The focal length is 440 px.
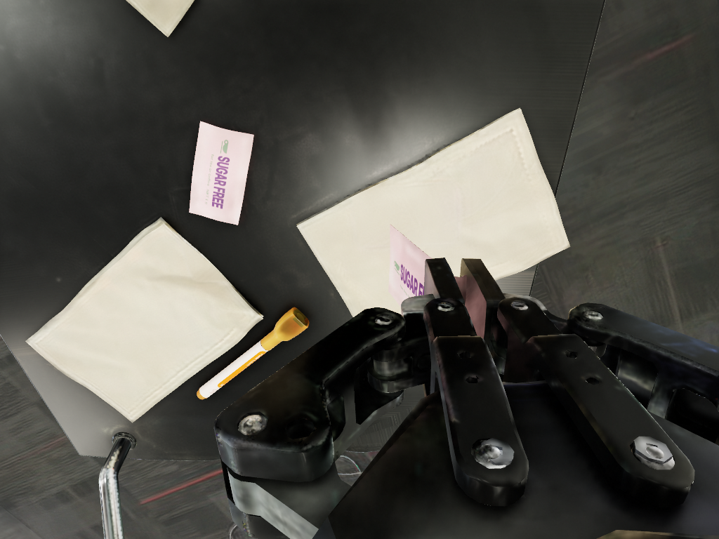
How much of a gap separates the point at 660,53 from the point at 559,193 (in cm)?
41.6

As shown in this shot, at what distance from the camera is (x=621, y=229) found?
133.5 centimetres

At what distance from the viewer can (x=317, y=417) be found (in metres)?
0.086

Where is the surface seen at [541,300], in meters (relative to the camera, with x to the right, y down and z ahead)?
(0.600, 0.103, 1.443)

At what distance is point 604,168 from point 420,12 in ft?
3.988

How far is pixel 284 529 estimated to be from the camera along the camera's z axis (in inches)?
3.24

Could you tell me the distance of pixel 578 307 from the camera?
12.4 centimetres

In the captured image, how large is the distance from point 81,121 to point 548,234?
1.052ft

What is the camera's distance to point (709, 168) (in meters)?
1.254

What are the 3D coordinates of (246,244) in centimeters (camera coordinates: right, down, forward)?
(-8.1, -1.8, 31.5)

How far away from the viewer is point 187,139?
28.5 centimetres

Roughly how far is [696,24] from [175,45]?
1370mm

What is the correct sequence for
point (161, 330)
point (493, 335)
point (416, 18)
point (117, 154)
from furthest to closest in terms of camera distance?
point (161, 330) → point (117, 154) → point (416, 18) → point (493, 335)

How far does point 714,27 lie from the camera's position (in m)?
1.107

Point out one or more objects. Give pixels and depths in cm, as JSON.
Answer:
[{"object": "orange marker", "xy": [248, 357], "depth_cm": 34.3}, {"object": "pink packet", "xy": [232, 160], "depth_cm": 28.7}, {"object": "beige rectangle", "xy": [144, 337], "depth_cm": 34.5}]

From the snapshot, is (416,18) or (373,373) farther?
(416,18)

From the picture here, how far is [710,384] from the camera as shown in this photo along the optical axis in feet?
0.319

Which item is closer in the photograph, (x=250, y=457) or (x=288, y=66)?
(x=250, y=457)
